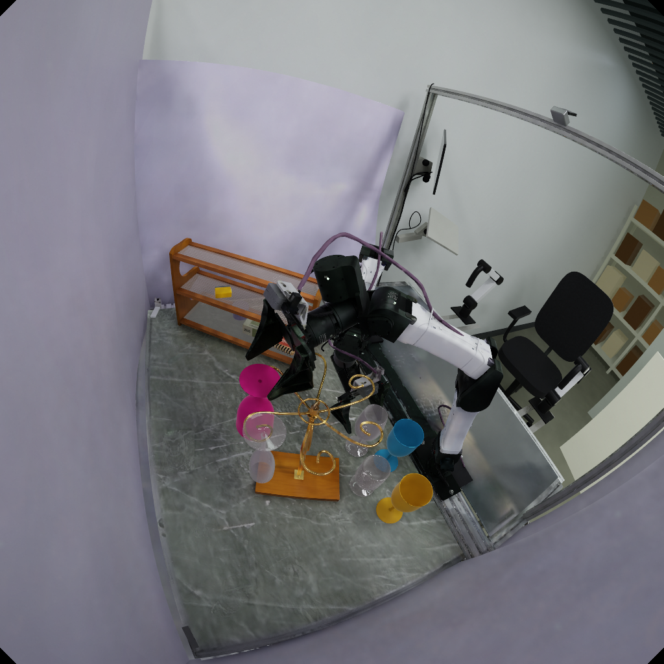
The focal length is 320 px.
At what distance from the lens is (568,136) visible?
0.506 m

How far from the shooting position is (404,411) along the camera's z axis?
98.4cm

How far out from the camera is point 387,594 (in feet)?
1.814

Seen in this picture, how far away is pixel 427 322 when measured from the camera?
0.505 m

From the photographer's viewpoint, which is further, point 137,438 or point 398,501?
point 137,438

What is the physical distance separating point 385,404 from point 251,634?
0.770 metres

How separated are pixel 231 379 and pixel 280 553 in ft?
1.738

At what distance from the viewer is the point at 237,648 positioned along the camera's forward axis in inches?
15.68

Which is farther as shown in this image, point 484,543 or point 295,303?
point 484,543

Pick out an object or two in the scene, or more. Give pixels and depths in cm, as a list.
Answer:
- brown wooden shelf rack (251, 302): 98.1 cm
- clear wine glass (261, 425): 48.9 cm
- blue wine glass (414, 436): 77.2 cm
- yellow wine glass (410, 491): 68.4 cm
- wine glass rack (292, 467): 75.2 cm

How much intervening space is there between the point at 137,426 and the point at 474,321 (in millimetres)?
1497

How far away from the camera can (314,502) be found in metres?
0.708

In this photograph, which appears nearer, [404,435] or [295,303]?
[295,303]

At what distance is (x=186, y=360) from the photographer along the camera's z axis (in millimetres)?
940

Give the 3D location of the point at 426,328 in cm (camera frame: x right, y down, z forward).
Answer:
(15.6, -0.6, 50.1)

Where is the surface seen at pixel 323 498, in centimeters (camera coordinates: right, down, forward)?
(-2.2, 41.2, 70.5)

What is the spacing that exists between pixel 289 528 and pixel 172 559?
29.2 cm

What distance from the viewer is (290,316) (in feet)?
1.633
